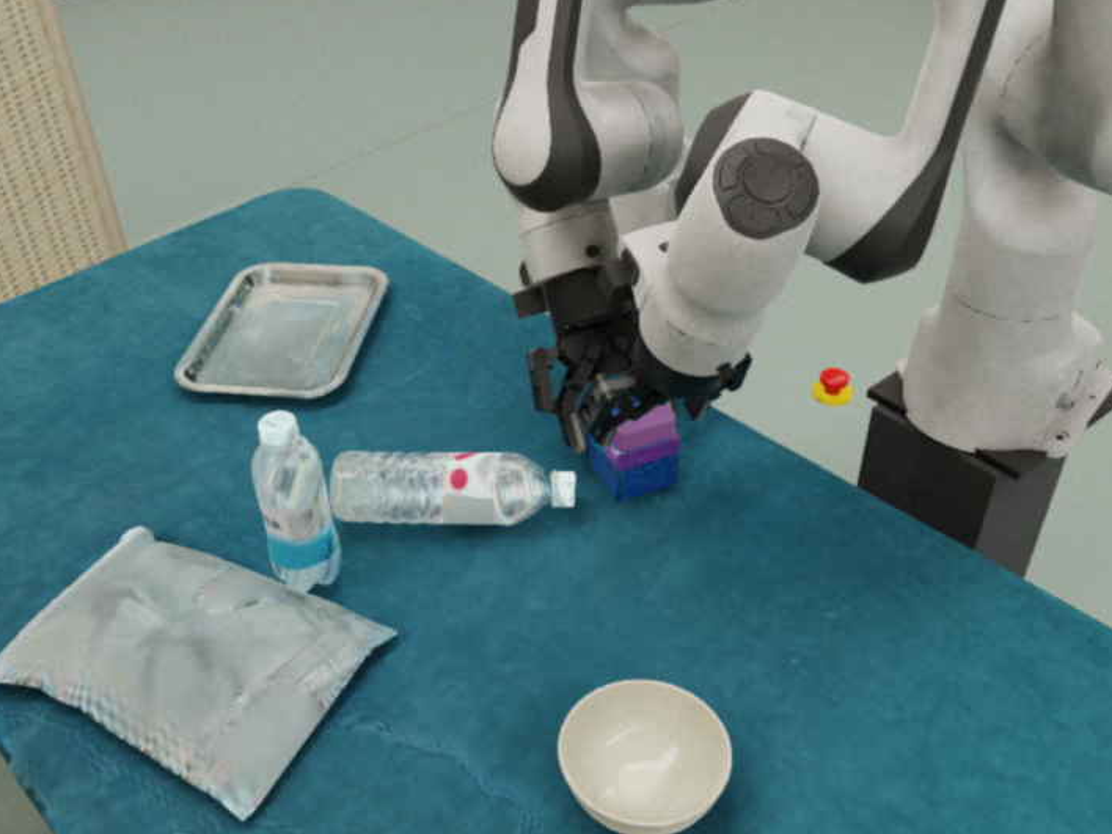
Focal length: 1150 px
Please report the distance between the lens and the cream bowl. Approximately 83.7 cm.
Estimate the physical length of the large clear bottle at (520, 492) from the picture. That's around 19.5 cm.
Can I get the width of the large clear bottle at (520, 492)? Probably around 6.4 cm.
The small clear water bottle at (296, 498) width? 5.4 cm, roughly.
